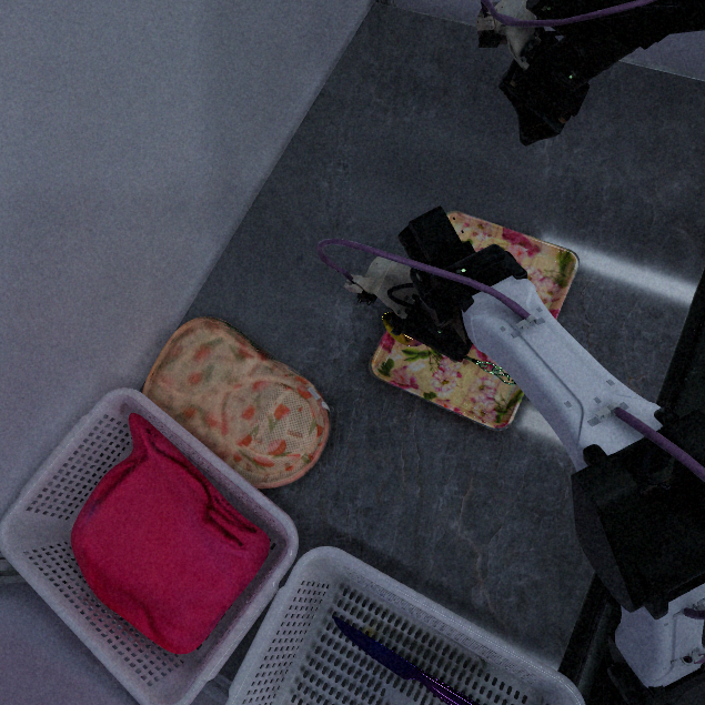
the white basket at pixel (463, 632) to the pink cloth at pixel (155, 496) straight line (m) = 0.422
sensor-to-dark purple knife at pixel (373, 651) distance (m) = 0.716
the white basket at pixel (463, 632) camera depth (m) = 0.618
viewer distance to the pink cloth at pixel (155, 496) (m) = 0.752
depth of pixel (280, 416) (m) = 0.805
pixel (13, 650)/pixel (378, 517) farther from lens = pixel (378, 517)
